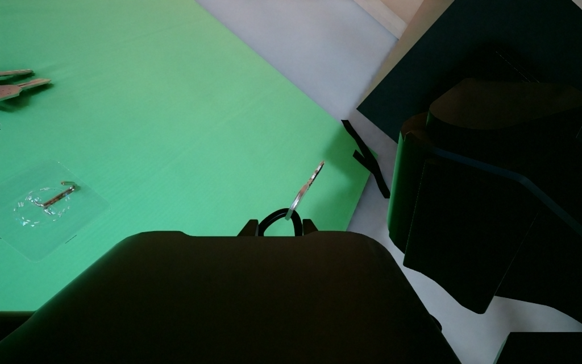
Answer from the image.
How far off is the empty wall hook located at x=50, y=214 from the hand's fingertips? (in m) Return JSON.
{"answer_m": 0.159}
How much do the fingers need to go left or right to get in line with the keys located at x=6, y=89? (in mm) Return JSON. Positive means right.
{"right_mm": -201}
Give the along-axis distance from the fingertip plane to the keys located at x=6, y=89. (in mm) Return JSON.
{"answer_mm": 112}
